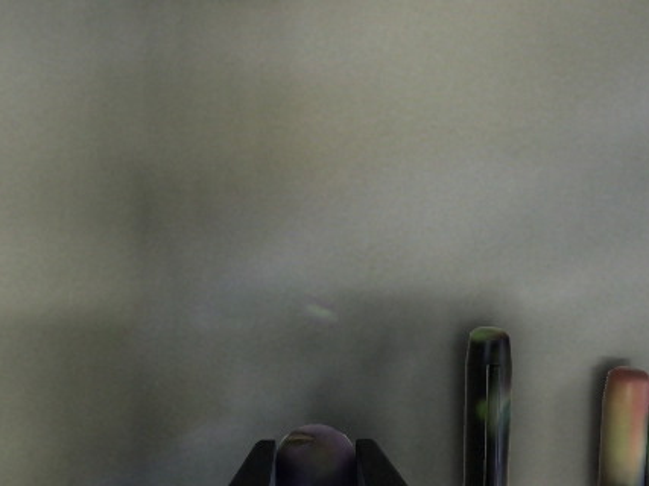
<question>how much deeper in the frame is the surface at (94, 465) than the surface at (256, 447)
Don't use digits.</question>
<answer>Twenty-five millimetres.</answer>
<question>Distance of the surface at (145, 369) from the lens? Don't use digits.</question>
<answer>One hundred twenty millimetres.</answer>
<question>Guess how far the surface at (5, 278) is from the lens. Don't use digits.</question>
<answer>One hundred sixteen millimetres.</answer>
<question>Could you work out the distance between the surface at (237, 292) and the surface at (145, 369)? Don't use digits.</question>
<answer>Twenty-five millimetres.</answer>
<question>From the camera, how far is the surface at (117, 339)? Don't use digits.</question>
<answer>One hundred nineteen millimetres.</answer>
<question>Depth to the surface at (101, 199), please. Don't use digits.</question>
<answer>One hundred fourteen millimetres.</answer>
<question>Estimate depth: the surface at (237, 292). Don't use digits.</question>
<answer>One hundred eighteen millimetres.</answer>
